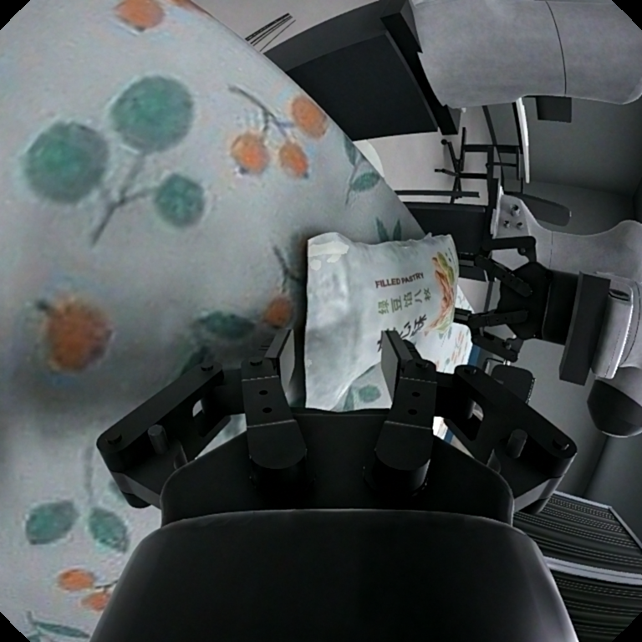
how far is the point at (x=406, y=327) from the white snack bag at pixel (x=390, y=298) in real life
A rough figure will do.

It comes to 1 inch.

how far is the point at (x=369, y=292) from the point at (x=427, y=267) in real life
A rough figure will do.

It comes to 3 inches.

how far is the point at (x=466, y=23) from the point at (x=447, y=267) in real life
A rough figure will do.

It comes to 10 inches.

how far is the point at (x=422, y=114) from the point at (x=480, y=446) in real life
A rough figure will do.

It comes to 13 inches.

